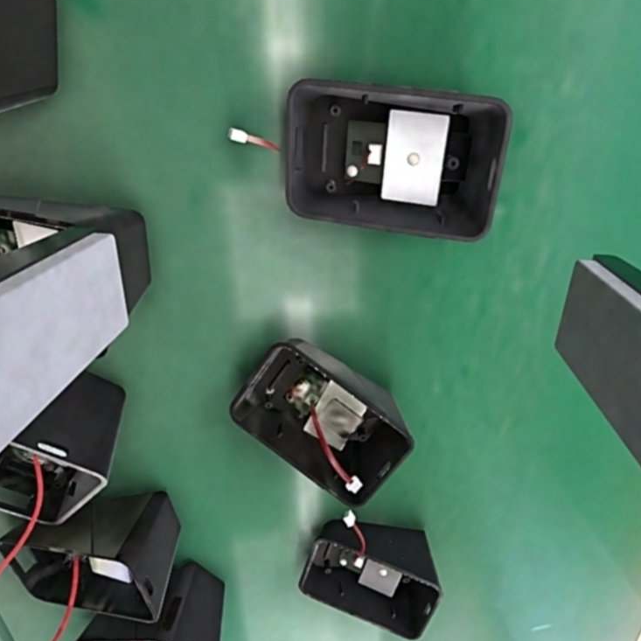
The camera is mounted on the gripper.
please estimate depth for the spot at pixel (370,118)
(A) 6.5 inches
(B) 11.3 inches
A
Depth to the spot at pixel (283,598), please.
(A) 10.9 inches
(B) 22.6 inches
A
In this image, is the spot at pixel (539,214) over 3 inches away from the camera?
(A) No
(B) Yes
B
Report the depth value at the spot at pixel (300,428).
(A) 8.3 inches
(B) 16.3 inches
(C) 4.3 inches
A
